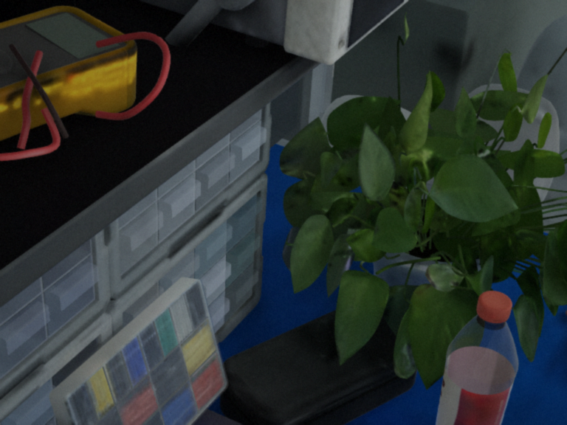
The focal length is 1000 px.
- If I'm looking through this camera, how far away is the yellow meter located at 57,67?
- Somewhere near 24.4 inches.
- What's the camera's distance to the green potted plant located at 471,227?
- I'd estimate 44.3 inches.
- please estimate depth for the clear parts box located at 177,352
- It's 37.4 inches away.
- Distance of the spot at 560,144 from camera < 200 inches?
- yes
